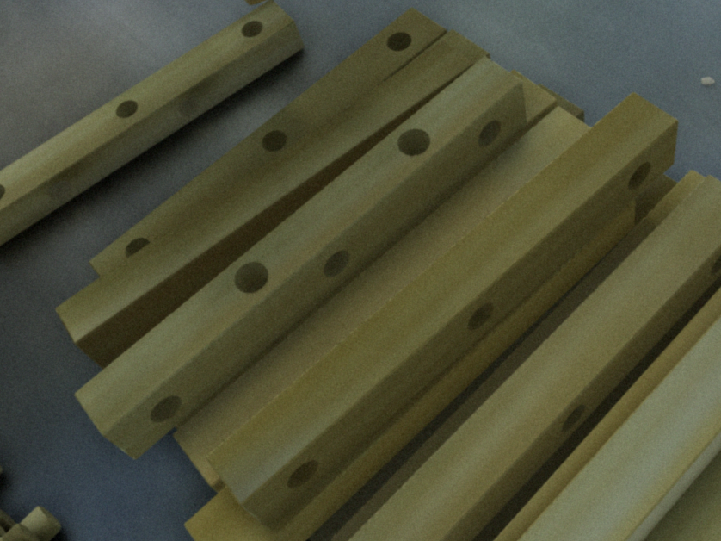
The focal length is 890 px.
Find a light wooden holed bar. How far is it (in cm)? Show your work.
Pixel: (209, 60)
Opposite edges: (112, 99), (145, 150)
Size in the image = √((145 − 112)² + (150 − 99)²) = 61 px
True size ≈ 2.1 cm
Distance from the camera = focal length × true size / size in the image = 890 × 2.1 / 61 = 30.6 cm
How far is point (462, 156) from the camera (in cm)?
24.1
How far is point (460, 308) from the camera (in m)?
0.206
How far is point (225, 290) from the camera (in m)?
0.222
